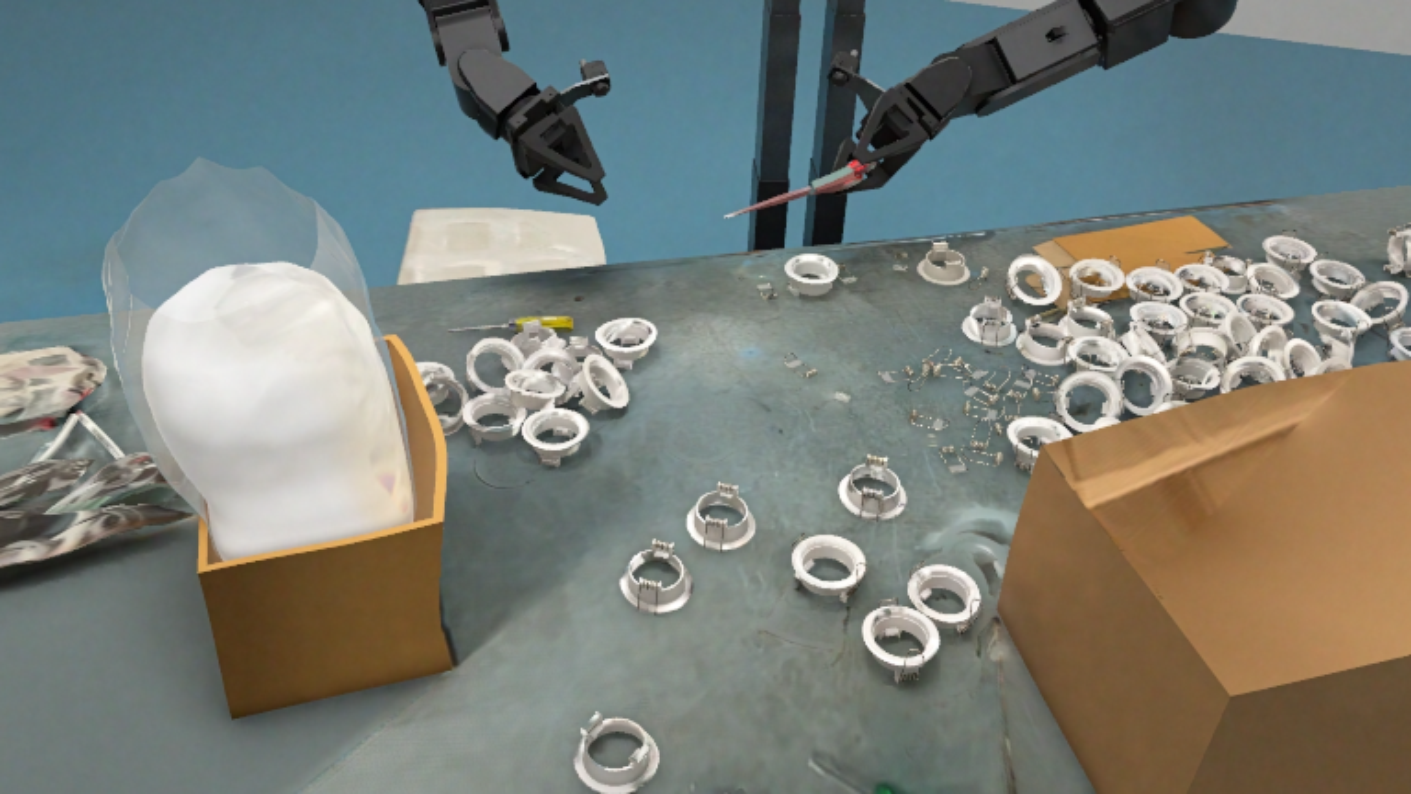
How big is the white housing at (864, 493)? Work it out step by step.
Physical size ~ 5.6 cm
Endpoints: (843, 504), (896, 478)
Size in the image = sqrt((896 - 843)**2 + (504 - 478)**2) = 59 px
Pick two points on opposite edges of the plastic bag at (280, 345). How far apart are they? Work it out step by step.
Physical size ~ 17.3 cm
Endpoints: (121, 383), (376, 323)
Size in the image = sqrt((376 - 121)**2 + (383 - 323)**2) = 262 px
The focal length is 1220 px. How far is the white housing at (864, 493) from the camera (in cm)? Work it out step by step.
Distance from the camera = focal length * physical size / size in the image = 1220 * 5.6 / 59 = 115.8 cm
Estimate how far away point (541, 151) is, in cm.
122.4
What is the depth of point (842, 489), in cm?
113.0
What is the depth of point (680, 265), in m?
1.440
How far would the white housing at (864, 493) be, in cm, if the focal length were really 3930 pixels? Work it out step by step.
Distance from the camera = focal length * physical size / size in the image = 3930 * 5.6 / 59 = 373.0 cm
